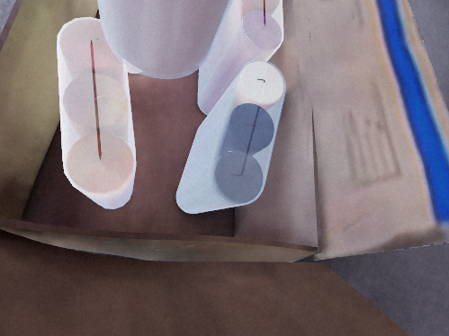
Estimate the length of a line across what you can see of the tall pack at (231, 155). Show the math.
True size ≈ 15.6 cm
Opposite edges: (213, 210), (263, 60)
Size in the image = √((263 - 213)² + (210 - 60)²) = 158 px
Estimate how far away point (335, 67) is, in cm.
25.6
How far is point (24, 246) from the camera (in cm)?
14.8
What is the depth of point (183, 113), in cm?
44.6
